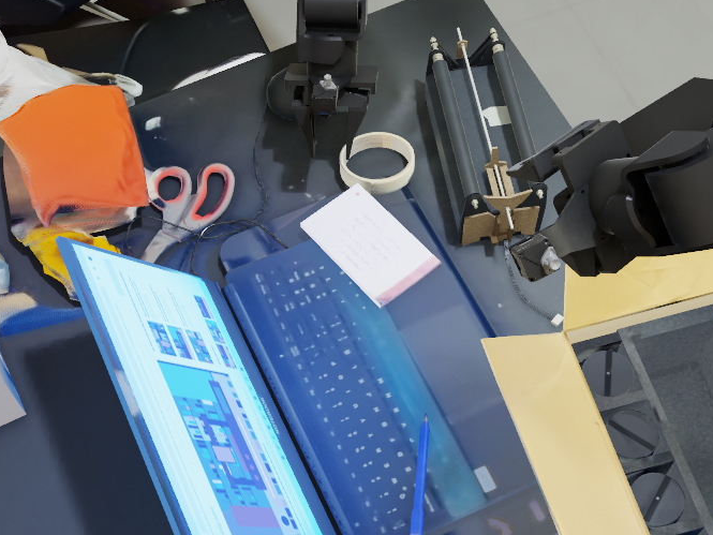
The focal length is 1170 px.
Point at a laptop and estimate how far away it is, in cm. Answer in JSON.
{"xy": [296, 316], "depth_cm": 126.2}
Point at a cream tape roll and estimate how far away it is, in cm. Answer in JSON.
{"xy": [385, 139], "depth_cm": 139.0}
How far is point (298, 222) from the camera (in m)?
1.339
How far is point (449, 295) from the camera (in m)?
1.263
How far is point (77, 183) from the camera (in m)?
1.326
